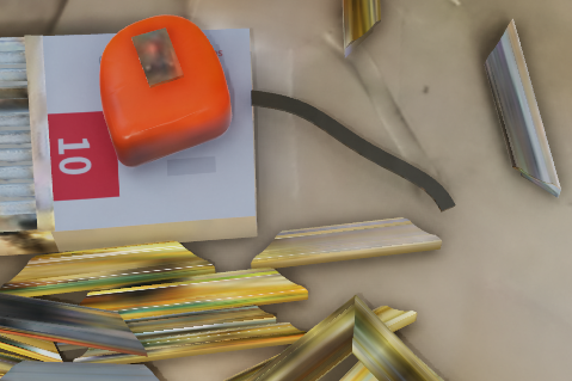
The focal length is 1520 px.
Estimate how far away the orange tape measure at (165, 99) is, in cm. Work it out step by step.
Actual size ≈ 7.5 cm
Edge pixels: (139, 21), (182, 150)
Apparent size = √((182 - 139)² + (150 - 21)²) = 136 px
Depth = focal length × actual size / apparent size = 1520 × 7.5 / 136 = 83.8 cm
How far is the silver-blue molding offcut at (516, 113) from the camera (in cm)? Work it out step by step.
Actual size ≈ 2.4 cm
Edge pixels: (499, 118), (538, 107)
Apparent size = √((538 - 499)² + (118 - 107)²) = 41 px
Depth = focal length × actual size / apparent size = 1520 × 2.4 / 41 = 89.0 cm
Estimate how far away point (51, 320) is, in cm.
83.3
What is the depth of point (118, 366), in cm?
82.9
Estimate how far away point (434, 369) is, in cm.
86.4
